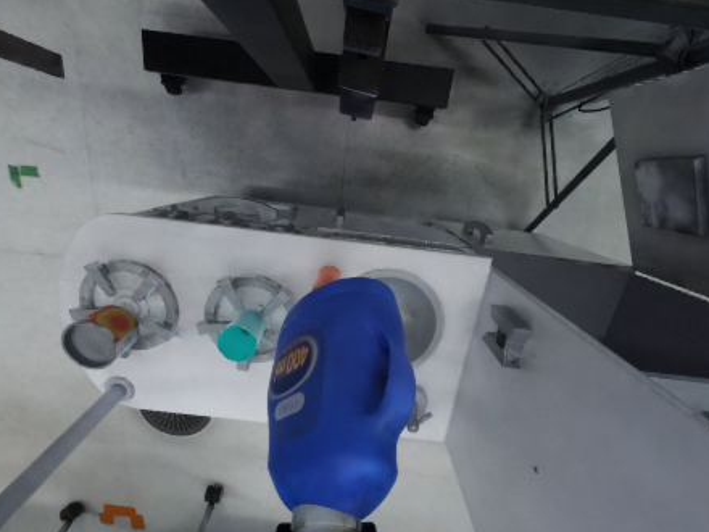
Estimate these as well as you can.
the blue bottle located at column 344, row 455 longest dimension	4 in
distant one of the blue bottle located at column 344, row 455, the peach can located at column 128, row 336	the peach can
